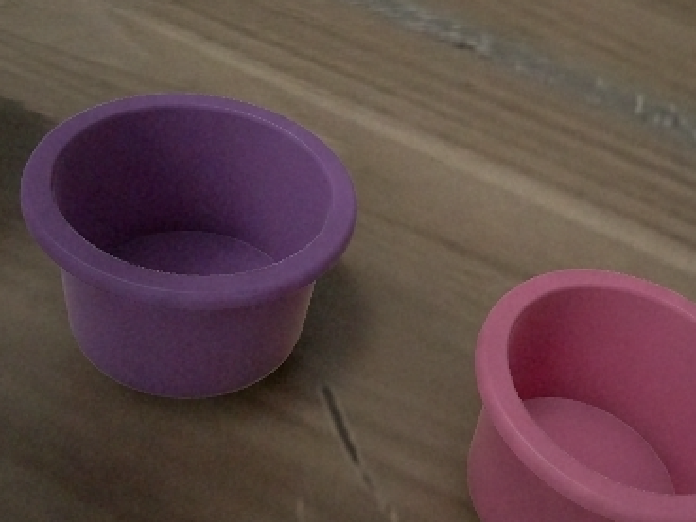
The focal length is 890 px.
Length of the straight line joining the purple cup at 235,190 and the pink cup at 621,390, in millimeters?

107

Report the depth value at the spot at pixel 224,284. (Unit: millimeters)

171

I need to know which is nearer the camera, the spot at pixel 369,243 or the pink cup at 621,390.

pink cup at 621,390

